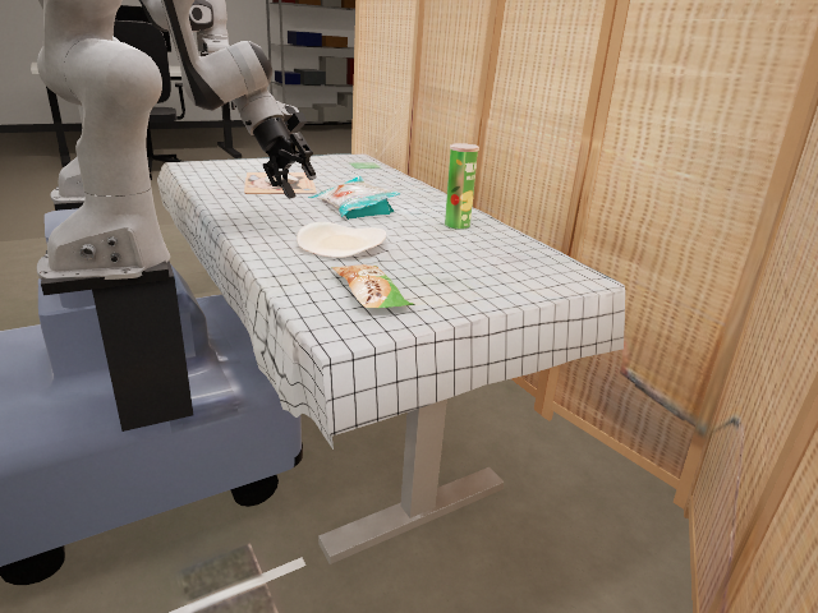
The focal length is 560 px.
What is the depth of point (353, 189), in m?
1.483
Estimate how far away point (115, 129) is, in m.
0.915
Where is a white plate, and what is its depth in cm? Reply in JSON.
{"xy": [335, 245], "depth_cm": 124.0}
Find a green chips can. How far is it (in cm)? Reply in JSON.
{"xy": [463, 174], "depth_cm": 135.3}
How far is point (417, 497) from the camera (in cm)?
142.3
